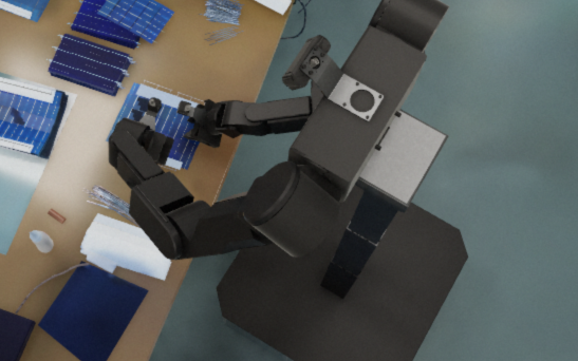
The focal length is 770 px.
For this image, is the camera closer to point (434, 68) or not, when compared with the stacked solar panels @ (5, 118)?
No
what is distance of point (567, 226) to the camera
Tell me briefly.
Close to 8.7 ft.
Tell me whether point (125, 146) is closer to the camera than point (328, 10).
Yes
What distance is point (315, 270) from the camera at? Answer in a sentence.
Point (315, 270) sits about 7.6 ft away.
